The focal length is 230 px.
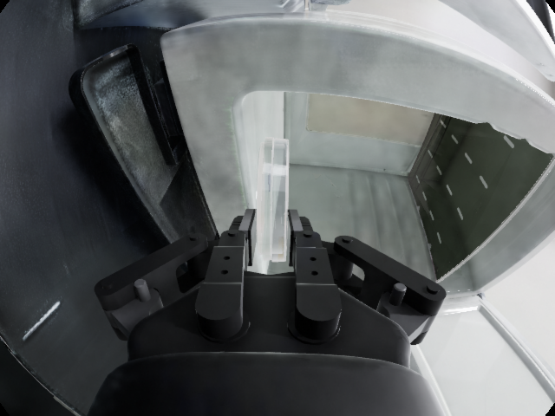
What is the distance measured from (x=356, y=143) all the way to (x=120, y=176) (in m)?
0.41

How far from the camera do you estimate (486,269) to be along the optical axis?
0.864 ft

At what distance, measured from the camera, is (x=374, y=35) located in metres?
0.07

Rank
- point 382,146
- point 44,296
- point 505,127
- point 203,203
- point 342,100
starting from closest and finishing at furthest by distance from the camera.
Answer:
point 44,296 → point 505,127 → point 203,203 → point 342,100 → point 382,146

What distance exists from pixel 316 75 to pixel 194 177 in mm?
146

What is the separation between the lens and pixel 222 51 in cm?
8.3

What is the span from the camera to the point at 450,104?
0.280 feet

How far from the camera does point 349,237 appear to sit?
4.21 inches

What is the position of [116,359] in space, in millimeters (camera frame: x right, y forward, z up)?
(-103, 103, -97)

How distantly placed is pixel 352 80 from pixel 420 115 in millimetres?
349

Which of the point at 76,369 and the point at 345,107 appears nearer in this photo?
the point at 76,369

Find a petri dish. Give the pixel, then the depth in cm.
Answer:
(264,222), 13.7 cm

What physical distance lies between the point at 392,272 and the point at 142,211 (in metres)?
0.12

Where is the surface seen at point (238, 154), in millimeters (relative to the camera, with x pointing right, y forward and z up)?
(-22, 129, 30)

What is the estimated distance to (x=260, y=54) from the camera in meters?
0.08

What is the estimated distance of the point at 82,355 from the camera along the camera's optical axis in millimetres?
76

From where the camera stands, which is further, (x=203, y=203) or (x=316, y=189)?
(x=316, y=189)

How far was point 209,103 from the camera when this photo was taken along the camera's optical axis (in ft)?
0.34
